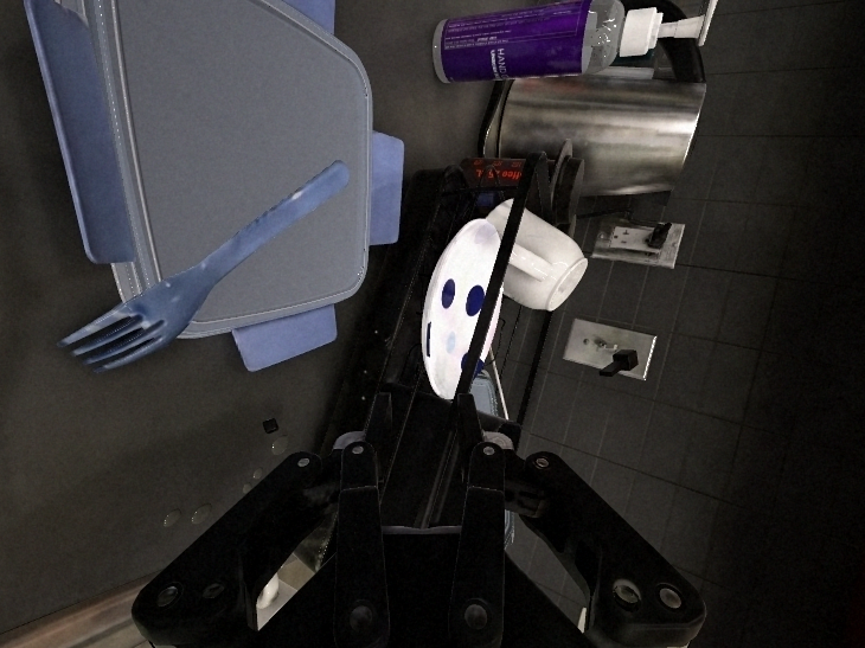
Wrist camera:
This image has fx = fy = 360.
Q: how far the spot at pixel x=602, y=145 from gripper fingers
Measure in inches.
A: 16.4 in
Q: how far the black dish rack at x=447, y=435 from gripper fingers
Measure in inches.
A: 3.1 in
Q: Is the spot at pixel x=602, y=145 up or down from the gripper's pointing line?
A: up
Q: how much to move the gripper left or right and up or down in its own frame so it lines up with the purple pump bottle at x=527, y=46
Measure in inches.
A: 3.2 in right, 7.9 in up
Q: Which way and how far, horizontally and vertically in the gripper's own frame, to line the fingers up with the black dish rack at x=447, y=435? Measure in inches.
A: 0.6 in right, 2.3 in down
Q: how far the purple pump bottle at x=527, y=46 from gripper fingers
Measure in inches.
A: 12.0 in
